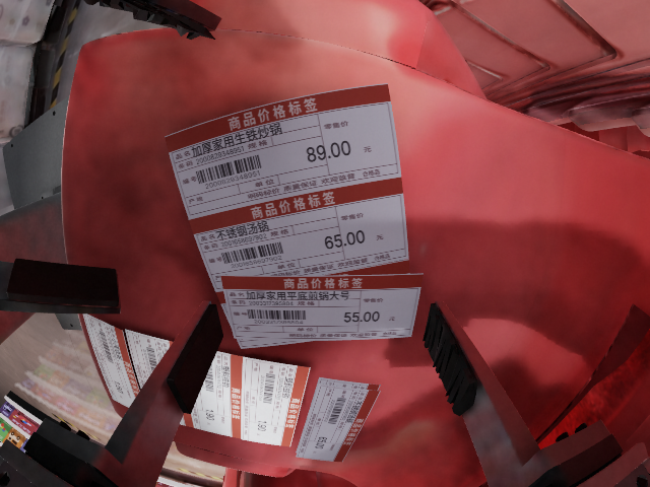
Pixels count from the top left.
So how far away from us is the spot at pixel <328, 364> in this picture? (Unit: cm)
15.5 centimeters
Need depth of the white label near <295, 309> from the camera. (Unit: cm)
13.2 centimeters
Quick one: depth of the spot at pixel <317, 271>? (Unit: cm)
12.7 centimeters
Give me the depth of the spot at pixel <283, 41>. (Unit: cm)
9.2 centimeters
